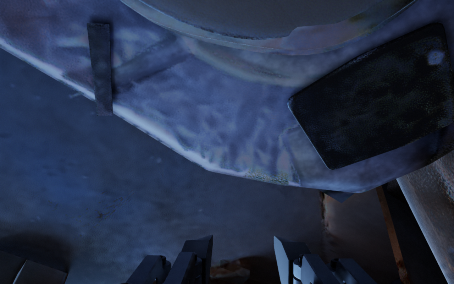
Q1. For the dark rectangular slab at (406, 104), what's the left/right correction for the gripper?
(A) left 164 millimeters (B) right 164 millimeters
A1. B

Q2. For the narrow grey strip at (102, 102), what's the left/right correction for the gripper?
(A) right 137 millimeters (B) left 137 millimeters
A2. B

Q3. For the spot at (365, 29), what's the left/right correction for the gripper?
(A) left 104 millimeters (B) right 104 millimeters
A3. B

Q4. For the spot at (426, 24), what's the left/right correction for the gripper?
(A) right 162 millimeters (B) left 162 millimeters
A4. A

